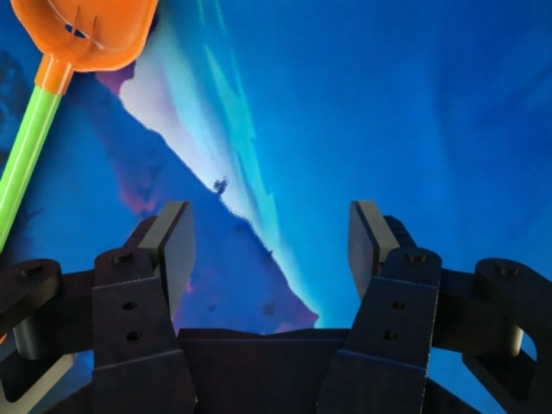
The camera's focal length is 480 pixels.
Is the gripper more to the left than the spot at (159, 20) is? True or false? false
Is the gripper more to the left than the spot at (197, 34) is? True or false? false
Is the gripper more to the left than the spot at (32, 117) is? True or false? false
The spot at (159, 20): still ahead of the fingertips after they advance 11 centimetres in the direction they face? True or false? true
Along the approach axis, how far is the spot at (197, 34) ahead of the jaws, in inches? ~9.9 inches
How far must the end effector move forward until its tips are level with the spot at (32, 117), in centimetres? ~22.1 centimetres
